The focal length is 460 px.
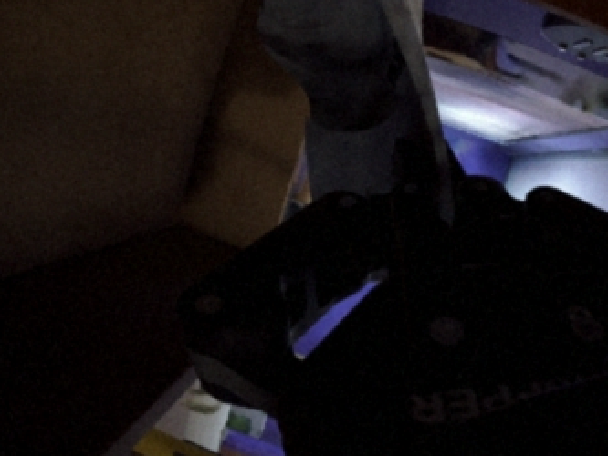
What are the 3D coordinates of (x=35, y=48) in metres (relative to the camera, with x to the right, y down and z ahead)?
(-0.124, -0.079, 0.174)

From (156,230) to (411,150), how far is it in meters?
0.265

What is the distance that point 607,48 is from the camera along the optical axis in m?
0.771

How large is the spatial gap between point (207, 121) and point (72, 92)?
0.574ft

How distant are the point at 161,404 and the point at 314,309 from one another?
0.092 meters

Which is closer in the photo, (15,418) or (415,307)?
(415,307)

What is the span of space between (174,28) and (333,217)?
0.759ft

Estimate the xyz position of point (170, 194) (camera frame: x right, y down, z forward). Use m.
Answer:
(-0.110, -0.027, 0.367)

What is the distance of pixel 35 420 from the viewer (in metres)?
0.124

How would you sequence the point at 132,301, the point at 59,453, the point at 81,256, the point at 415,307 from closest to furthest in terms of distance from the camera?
1. the point at 415,307
2. the point at 59,453
3. the point at 132,301
4. the point at 81,256

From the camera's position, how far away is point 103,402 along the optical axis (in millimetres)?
147

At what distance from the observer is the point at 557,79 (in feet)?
4.814

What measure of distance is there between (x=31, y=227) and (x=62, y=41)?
0.095 m

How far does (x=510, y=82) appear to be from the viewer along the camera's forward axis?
1.520m

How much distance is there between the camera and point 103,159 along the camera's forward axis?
26.0cm

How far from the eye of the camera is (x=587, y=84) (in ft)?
4.737

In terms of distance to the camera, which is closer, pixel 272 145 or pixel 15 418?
pixel 15 418

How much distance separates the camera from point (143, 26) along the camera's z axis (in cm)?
24.6

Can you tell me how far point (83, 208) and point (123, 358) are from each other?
0.115 metres

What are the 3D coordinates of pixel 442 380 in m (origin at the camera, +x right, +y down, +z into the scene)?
(0.023, 0.026, 0.071)

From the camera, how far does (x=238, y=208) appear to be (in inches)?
15.16

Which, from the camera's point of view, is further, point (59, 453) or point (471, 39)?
point (471, 39)

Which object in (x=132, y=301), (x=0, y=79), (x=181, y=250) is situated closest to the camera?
(x=0, y=79)
